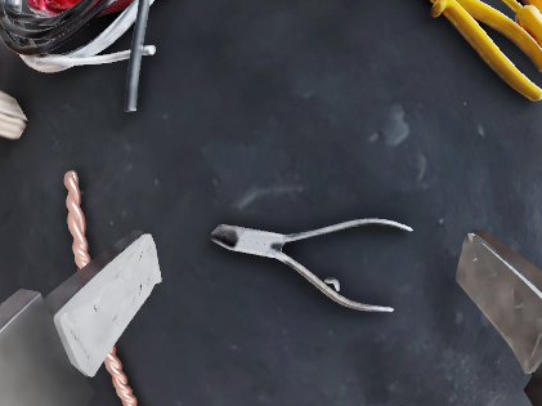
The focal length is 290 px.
* **the wooden block at x=12, y=119 depth along approach from fingertips:** 85 millimetres.
* **claw alignment to the wooden block at x=12, y=119:** Left: 227 millimetres, then up: 71 millimetres.
* **distance from fingertips to the yellow long-nose pliers at x=456, y=0:** 204 millimetres.
* **the surface at x=489, y=174 L/R of the fingertips:** Right.
